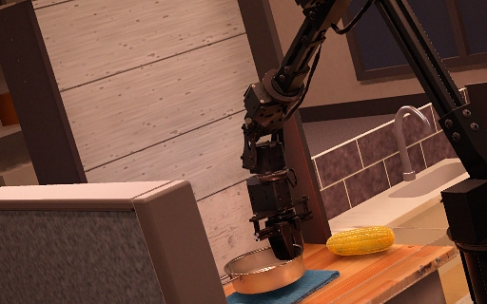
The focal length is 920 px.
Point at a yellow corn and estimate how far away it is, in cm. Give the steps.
Location: (344, 243)
Edges: (327, 246), (394, 236)
Apparent size = √((394 - 327)² + (246 - 236)²) = 68 px
Real size ≈ 8.8 cm
Distance = focal length × real size / apparent size = 920 × 8.8 / 68 = 119.1 cm
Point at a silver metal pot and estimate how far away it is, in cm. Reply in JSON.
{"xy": [256, 264], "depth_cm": 114.2}
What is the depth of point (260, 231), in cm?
109.4
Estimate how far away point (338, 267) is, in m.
1.14
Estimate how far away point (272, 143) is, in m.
1.11
